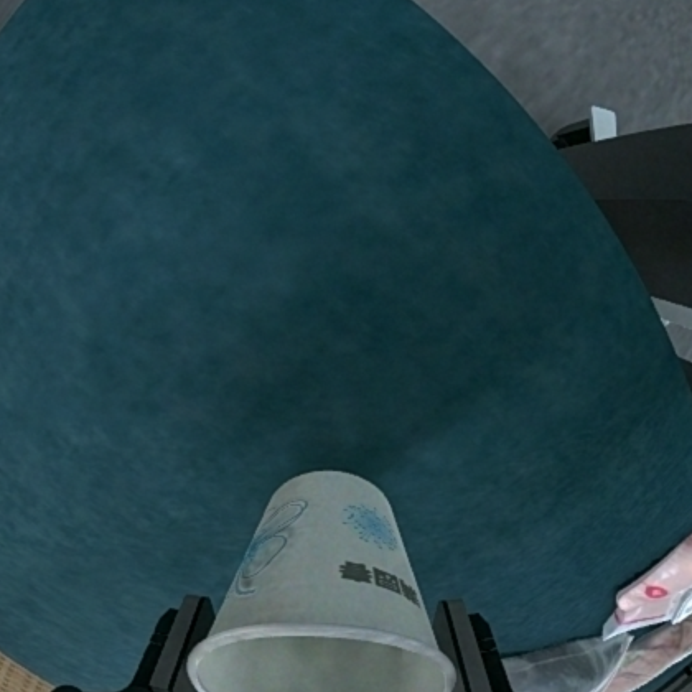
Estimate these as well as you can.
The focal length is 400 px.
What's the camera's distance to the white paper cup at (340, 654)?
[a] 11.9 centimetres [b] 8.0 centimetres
a
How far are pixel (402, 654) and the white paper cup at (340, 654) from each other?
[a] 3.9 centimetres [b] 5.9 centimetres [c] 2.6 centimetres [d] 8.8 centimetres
c
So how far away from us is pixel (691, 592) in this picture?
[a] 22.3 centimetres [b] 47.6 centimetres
a
